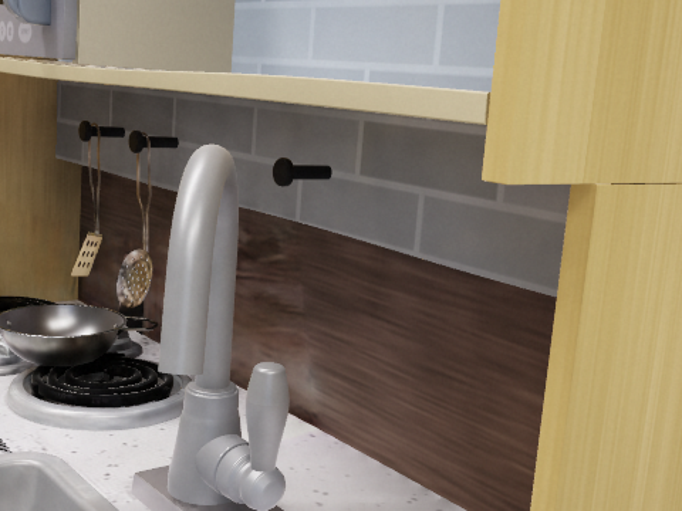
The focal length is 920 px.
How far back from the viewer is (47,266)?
3.062 feet

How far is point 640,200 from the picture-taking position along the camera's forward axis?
0.359 meters

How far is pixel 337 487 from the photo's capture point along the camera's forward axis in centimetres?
56.3

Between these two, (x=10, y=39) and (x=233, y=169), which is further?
(x=10, y=39)

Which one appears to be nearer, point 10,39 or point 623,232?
point 623,232

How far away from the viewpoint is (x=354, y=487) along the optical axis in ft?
1.853

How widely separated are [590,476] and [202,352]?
0.166 metres

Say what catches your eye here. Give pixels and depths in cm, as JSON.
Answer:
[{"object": "tap spout", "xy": [210, 229], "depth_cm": 38.5}, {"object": "silver skimmer ladle", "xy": [130, 283], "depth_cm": 73.8}, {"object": "slotted spatula", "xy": [83, 260], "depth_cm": 80.2}, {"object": "tap lever", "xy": [269, 433], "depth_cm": 45.6}, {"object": "steel wok", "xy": [71, 338], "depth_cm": 65.6}]

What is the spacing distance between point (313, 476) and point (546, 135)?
328mm

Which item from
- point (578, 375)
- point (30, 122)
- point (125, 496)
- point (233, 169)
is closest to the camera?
point (578, 375)

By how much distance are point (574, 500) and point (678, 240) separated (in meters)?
0.114

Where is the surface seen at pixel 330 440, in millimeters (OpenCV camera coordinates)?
(-7, 128, 636)

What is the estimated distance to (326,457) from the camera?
60.6 cm

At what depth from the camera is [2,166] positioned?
885 millimetres

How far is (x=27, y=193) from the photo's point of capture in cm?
90.6

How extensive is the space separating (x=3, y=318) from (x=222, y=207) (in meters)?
0.313

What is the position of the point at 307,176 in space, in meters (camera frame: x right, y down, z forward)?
(-0.021, -0.049, 0.569)

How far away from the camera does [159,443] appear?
0.607m
